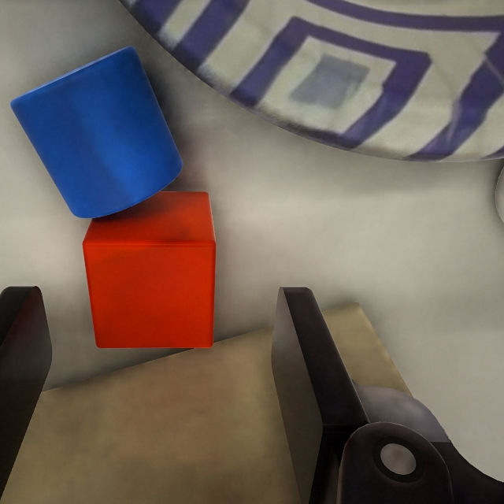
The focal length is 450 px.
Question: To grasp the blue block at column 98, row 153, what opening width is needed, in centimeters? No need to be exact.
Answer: The span of the blue block at column 98, row 153 from edge to edge is 3 centimeters.

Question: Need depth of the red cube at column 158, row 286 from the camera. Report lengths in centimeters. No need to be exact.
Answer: The red cube at column 158, row 286 appears at a camera distance of 10 centimeters.

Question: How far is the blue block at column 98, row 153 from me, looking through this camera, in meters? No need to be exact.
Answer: The distance between the lens and the blue block at column 98, row 153 is 0.09 meters.

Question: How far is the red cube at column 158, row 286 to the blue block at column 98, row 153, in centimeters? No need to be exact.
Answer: Between the red cube at column 158, row 286 and the blue block at column 98, row 153, the distance is 3 centimeters.

